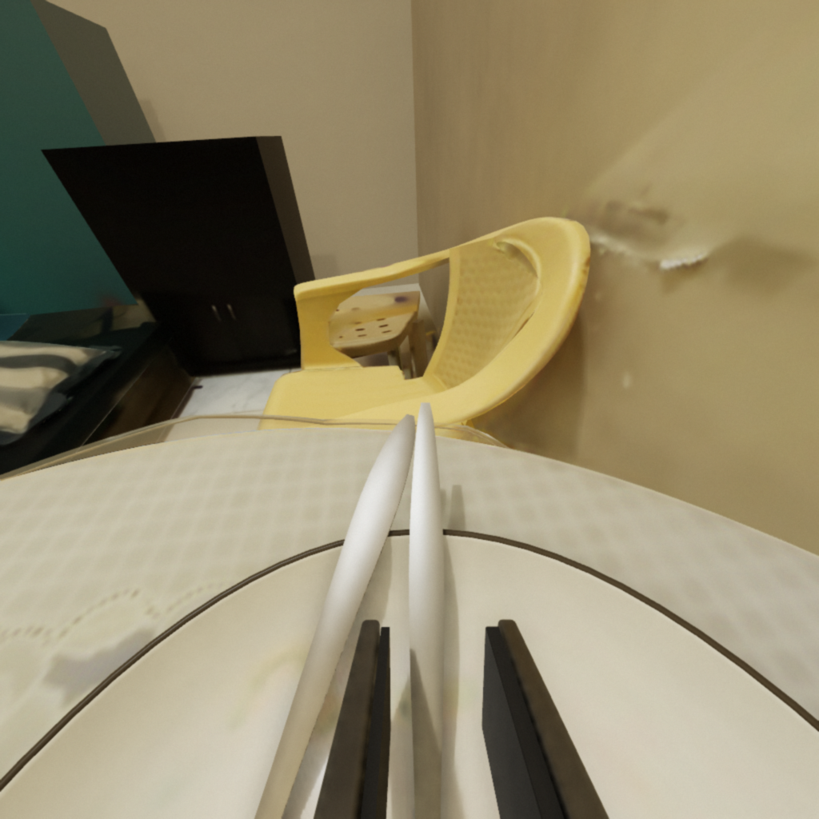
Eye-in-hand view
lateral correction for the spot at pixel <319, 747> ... left
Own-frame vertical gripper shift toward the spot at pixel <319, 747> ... down
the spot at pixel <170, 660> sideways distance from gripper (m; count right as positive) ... -0.072
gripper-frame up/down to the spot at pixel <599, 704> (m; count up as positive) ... -0.019
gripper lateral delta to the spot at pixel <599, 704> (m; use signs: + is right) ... 0.046
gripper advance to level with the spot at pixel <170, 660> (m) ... 0.009
